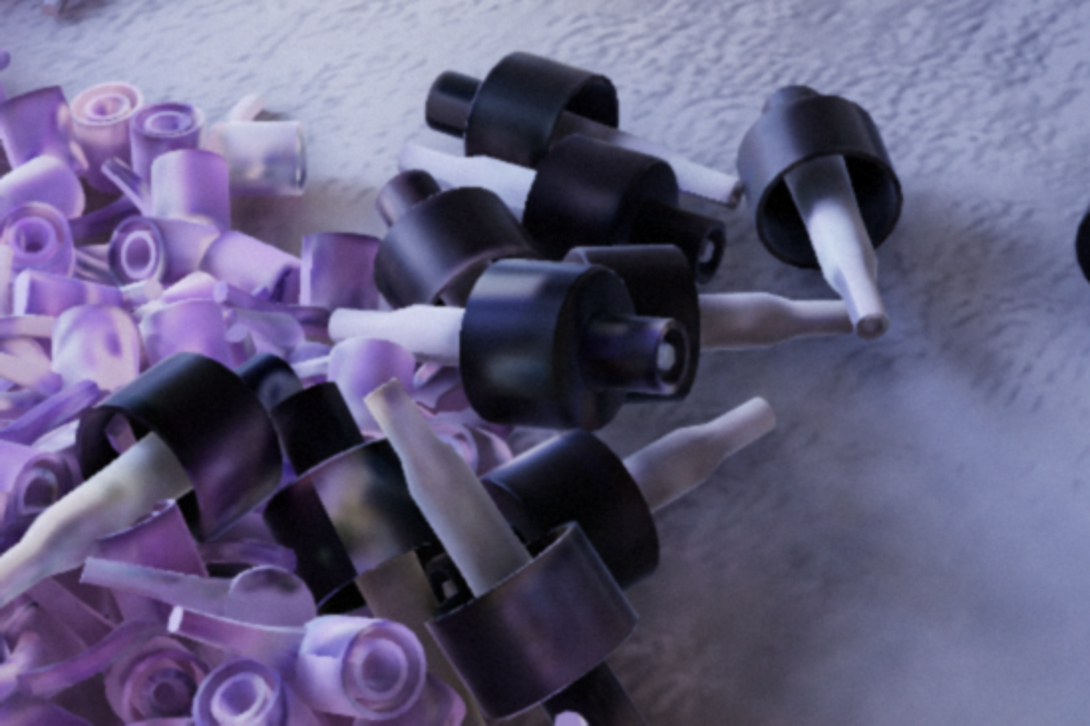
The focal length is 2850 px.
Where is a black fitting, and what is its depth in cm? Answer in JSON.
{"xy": [553, 372], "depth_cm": 50.3}
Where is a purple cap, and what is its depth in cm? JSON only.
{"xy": [378, 659], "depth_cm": 46.1}
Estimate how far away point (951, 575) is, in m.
0.517
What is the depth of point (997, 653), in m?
0.502
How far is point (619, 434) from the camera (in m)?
0.551
